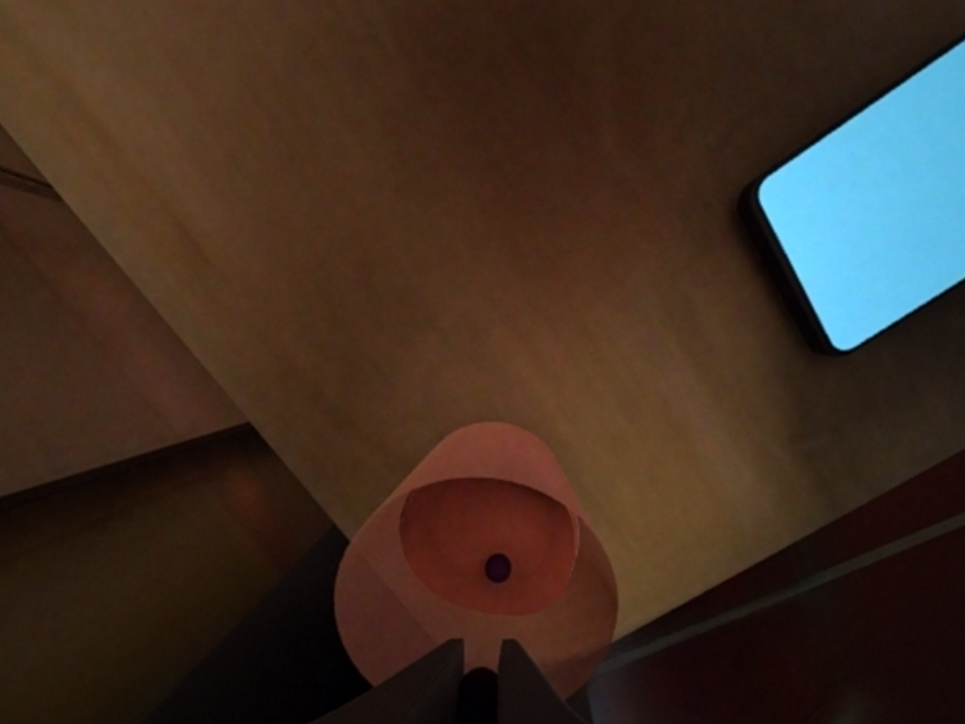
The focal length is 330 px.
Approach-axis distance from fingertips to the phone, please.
1.5 in
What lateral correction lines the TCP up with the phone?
6.2 in to the right
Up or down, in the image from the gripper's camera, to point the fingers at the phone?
up
